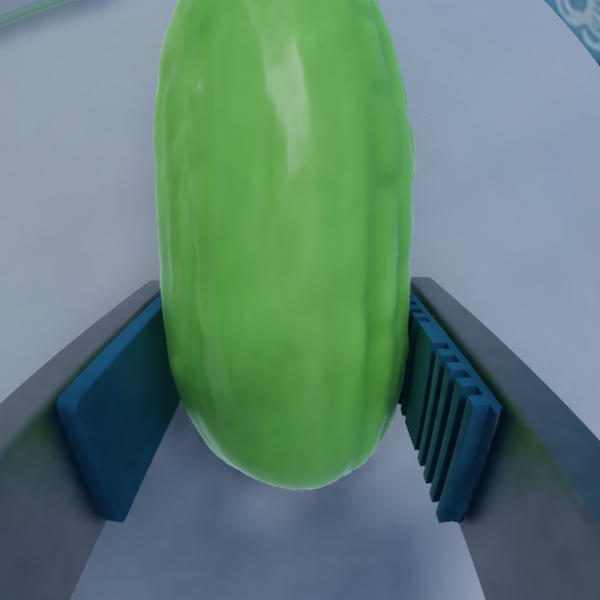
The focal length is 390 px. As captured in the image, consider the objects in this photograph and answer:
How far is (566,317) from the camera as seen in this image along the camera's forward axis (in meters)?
0.137

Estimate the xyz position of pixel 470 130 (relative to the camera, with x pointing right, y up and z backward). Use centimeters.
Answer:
(7.0, 7.0, -13.9)

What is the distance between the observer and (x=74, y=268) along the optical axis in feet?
0.339

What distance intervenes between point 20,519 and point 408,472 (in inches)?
4.44

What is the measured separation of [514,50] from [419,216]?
0.133 meters

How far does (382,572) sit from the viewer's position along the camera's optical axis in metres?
0.108

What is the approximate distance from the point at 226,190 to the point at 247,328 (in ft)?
0.061

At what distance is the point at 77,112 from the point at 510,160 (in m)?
0.169

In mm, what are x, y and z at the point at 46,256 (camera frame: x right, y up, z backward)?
(-78, 14, -102)

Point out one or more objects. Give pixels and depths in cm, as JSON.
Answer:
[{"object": "green bitter melon", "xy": [330, 143], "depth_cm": 4.8}]

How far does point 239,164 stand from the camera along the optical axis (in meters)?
0.049

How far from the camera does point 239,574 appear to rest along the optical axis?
0.099 m

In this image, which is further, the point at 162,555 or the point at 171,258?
the point at 162,555

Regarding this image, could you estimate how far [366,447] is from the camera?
6.3 centimetres

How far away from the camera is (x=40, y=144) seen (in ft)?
0.346

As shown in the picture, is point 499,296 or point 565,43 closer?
point 499,296

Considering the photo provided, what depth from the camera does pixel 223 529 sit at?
0.332 feet

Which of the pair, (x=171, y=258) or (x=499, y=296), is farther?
(x=499, y=296)
